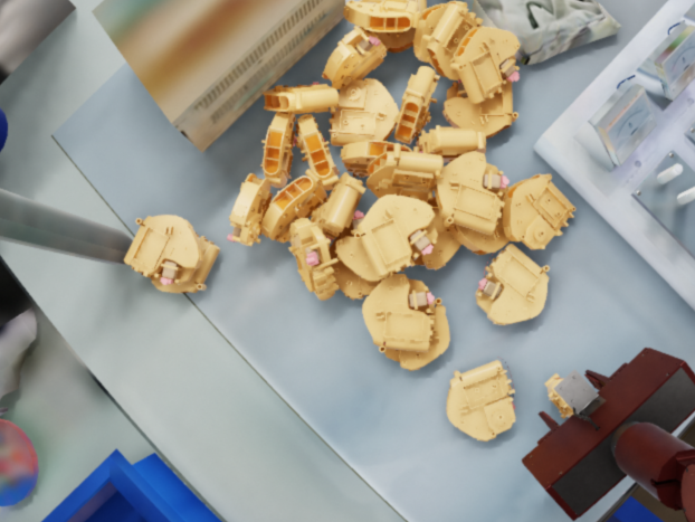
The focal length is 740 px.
Find the distance between the test fixture seen at [651, 144] and the camera.

Around 752 millimetres

Checking: how far is the loose gearbox seen at [344, 202] from my camera right now?

Around 759 millimetres

Is the camera closer to the tan box seen at [247, 1] than to the point at [397, 50]?

Yes

